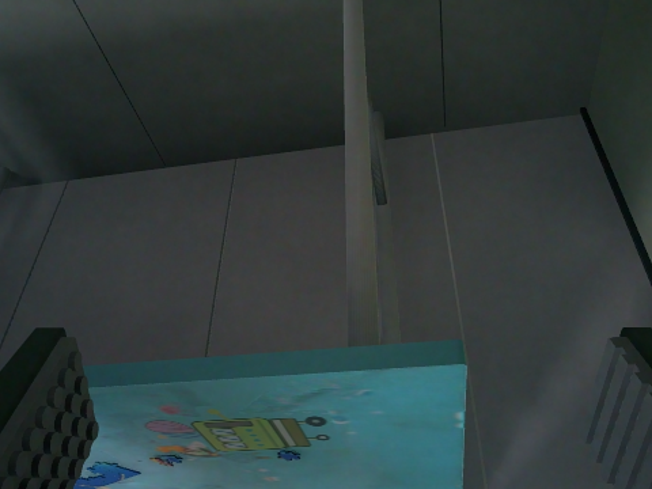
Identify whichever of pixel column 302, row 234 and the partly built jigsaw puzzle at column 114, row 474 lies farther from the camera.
Pixel column 302, row 234
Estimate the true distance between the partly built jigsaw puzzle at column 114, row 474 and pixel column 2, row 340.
62.0 cm
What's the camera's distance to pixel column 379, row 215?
96.4 cm
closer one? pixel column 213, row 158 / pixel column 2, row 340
Pixel column 2, row 340
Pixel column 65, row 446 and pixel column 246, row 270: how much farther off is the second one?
94.7 cm
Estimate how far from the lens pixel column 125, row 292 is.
105.4 cm
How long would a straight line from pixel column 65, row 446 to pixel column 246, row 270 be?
95.3 cm
